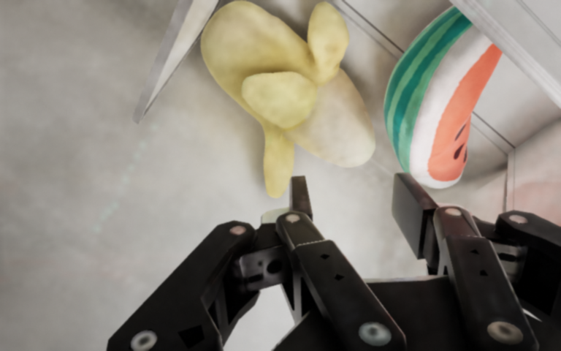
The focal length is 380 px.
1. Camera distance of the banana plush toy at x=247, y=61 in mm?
205 millimeters
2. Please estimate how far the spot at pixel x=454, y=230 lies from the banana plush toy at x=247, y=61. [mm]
139 millimeters
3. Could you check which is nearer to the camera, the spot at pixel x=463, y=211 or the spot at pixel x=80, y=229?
The spot at pixel x=463, y=211
